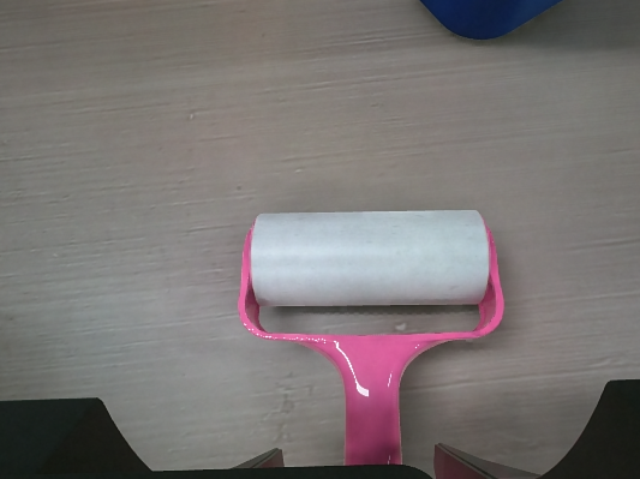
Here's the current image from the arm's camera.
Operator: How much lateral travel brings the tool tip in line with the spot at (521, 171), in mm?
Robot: Right: 91 mm
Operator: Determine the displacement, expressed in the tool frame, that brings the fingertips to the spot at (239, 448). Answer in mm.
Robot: Left: 53 mm, down: 34 mm, forward: 32 mm
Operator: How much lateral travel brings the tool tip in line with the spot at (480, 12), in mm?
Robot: Right: 69 mm
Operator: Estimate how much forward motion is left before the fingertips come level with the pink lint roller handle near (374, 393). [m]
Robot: Roughly 0.014 m
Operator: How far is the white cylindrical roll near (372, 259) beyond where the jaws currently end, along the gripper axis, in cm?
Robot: Roughly 4.9 cm
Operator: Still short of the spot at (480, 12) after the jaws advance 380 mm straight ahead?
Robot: No
